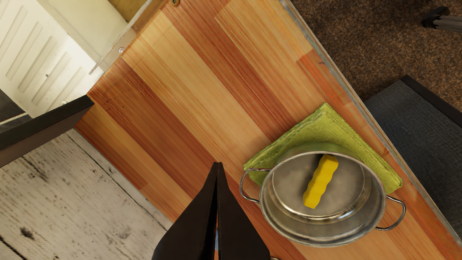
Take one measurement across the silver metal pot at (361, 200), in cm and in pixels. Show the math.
Physical size ≈ 9.8 cm
Edges: (280, 155), (360, 238)
Apparent size = √((360 - 280)² + (238 - 155)²) = 115 px
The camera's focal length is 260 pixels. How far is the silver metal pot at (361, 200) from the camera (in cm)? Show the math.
Depth = focal length · physical size / apparent size = 260 · 9.8 / 115 = 22.2 cm
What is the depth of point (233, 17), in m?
0.205
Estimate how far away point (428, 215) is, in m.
0.241
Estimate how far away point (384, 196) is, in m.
0.200
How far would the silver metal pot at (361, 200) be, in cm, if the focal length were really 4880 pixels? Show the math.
Depth = focal length · physical size / apparent size = 4880 · 9.8 / 115 = 415.9 cm
